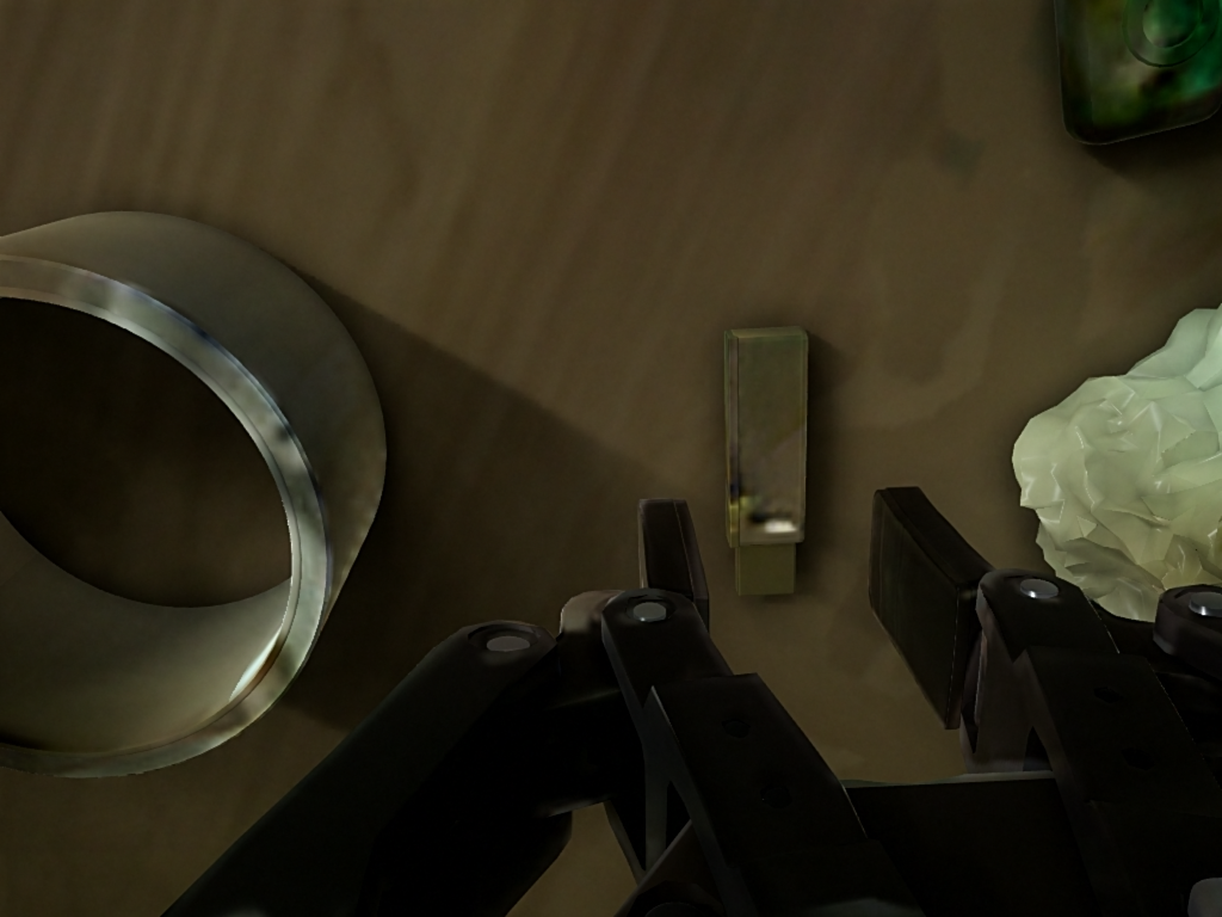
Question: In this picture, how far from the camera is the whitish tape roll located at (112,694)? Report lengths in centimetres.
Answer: 18.9

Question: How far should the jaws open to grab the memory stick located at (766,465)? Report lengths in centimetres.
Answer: 1.6

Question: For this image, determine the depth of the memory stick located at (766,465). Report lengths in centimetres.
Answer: 20.4

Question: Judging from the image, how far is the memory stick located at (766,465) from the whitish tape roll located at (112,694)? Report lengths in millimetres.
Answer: 130

